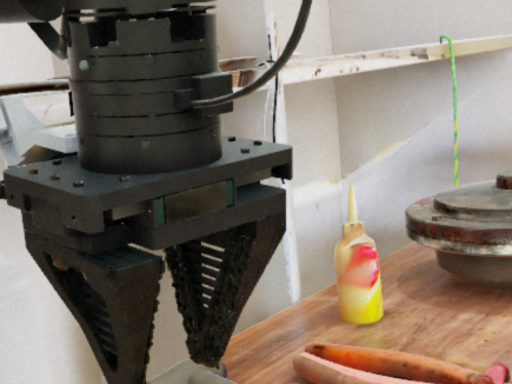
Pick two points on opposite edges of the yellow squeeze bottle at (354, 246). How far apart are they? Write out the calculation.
Real size: about 11.8 cm
Edge pixels: (350, 186), (361, 323)
Size in the image = sqrt((361 - 350)^2 + (323 - 186)^2) = 137 px
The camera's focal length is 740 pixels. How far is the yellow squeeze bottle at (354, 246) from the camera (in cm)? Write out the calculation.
Distance = focal length * real size / size in the image = 740 * 11.8 / 137 = 63.7 cm
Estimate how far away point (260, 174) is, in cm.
29.6
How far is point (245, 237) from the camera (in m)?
0.299
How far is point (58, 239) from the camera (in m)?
0.278
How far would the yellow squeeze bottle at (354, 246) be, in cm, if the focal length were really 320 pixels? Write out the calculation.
Distance = focal length * real size / size in the image = 320 * 11.8 / 137 = 27.6 cm
